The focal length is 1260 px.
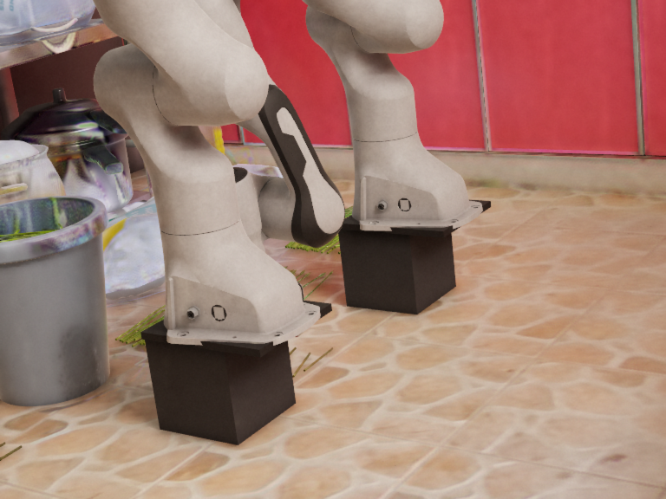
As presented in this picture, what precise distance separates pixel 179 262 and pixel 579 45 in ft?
4.005

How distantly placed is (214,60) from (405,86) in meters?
0.558

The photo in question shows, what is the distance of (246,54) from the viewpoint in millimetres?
1589

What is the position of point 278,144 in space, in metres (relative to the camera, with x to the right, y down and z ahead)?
(-0.078, -0.151, 1.813)

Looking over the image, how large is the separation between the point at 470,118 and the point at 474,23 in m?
0.209

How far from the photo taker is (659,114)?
253.5 cm

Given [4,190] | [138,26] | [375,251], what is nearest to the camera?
[138,26]

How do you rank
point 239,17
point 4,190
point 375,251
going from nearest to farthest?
point 239,17 → point 375,251 → point 4,190

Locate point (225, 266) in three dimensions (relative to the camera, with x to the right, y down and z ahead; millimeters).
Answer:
(-142, 22, 1668)

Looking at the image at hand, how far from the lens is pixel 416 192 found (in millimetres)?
2048

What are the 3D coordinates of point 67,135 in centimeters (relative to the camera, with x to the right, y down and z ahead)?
(-52.8, -22.7, 250.6)

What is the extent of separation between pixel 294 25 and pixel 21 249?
1307 millimetres

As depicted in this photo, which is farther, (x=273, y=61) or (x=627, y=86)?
(x=273, y=61)

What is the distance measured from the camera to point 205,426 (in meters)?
1.738

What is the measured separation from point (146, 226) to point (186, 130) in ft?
2.287

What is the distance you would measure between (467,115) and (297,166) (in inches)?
40.00

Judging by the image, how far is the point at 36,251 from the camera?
71.37 inches

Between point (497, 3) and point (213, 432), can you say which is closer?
point (213, 432)

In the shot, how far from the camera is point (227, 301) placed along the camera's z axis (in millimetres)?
1661

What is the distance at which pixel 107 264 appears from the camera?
2.318 m

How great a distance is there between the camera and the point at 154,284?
2362 mm

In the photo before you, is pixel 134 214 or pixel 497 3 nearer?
pixel 134 214

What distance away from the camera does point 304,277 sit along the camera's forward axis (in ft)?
7.716
